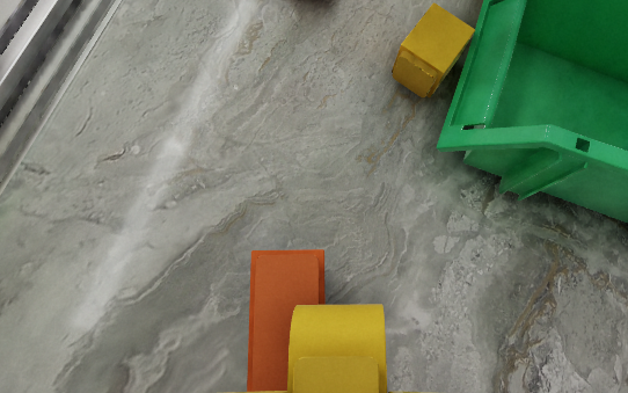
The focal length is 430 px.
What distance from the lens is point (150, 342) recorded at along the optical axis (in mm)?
243

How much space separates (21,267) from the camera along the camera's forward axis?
253 mm

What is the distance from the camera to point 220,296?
24.9cm

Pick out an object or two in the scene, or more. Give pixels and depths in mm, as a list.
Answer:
- green container (604, 46): 264 mm
- yellow toy brick (411, 63): 257 mm

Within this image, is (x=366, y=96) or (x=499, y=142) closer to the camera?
(x=499, y=142)

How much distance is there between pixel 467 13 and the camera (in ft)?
0.988

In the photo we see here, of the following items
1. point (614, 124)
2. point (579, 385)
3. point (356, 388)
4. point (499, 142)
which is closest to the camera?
point (356, 388)

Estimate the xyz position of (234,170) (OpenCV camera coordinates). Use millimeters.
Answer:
(-47, -16, 268)

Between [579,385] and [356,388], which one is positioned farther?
[579,385]

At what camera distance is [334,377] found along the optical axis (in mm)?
131

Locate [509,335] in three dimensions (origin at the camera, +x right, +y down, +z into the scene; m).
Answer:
(0.117, 0.083, 0.244)

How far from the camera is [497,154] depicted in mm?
241

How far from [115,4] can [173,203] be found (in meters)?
0.160

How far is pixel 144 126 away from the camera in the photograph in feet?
0.902

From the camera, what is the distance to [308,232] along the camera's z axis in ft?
0.850

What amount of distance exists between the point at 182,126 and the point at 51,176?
0.078 m

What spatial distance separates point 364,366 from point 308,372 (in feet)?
0.057

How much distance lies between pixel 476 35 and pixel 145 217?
0.229 metres
